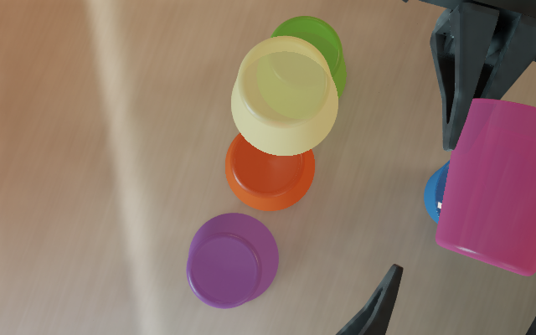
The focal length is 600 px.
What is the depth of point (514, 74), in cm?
31.8
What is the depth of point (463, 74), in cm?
32.2
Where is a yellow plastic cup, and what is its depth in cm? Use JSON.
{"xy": [267, 97], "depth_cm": 35.3}
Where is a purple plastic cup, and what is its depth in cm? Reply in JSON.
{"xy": [249, 252], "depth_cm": 43.3}
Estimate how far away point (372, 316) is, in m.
0.32
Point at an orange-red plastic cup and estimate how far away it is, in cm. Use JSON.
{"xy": [253, 177], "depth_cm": 43.6}
